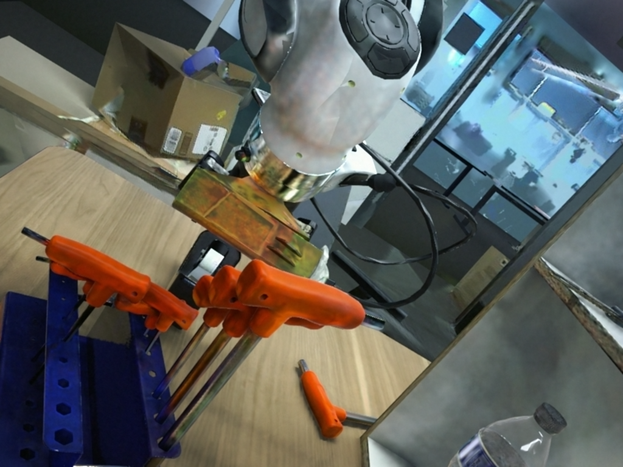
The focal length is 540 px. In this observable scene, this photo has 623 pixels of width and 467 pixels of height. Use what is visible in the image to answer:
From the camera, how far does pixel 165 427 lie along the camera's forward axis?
1.287ft

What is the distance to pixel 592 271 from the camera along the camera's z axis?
0.57 metres

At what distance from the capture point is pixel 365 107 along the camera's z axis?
385 millimetres

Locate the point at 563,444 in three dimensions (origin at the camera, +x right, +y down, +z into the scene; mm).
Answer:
(305, 255, 655)

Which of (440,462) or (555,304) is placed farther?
(440,462)

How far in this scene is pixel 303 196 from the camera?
19.16 inches

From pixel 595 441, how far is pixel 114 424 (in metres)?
0.56

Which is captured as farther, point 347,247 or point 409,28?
point 347,247

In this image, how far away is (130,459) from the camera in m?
0.38

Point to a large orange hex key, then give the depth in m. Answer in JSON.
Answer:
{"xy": [320, 401], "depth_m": 0.654}

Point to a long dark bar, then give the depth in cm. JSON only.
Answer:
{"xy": [359, 276], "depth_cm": 130.4}

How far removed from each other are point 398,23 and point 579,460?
0.58 metres

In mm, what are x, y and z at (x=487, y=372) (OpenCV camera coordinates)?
(203, 161, 625)

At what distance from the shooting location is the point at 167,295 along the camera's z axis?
0.42 meters

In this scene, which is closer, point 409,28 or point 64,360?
point 409,28

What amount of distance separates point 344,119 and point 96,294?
218 millimetres

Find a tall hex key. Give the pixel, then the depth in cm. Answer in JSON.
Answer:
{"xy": [280, 291], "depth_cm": 31.3}

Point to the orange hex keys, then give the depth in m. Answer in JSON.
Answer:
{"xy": [78, 258], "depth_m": 0.367}

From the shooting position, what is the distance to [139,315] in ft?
1.55

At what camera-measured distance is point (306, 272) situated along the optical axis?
0.47 metres

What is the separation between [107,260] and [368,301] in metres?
0.23
